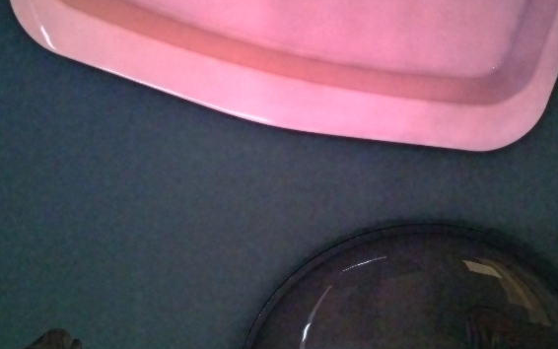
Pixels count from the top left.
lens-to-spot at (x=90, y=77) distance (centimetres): 25.5
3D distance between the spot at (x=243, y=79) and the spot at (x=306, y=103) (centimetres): 1.9
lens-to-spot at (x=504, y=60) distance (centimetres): 25.4
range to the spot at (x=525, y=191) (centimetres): 27.0
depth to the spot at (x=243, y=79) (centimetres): 24.6
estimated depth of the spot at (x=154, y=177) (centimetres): 26.6
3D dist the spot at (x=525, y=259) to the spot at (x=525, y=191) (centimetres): 2.1
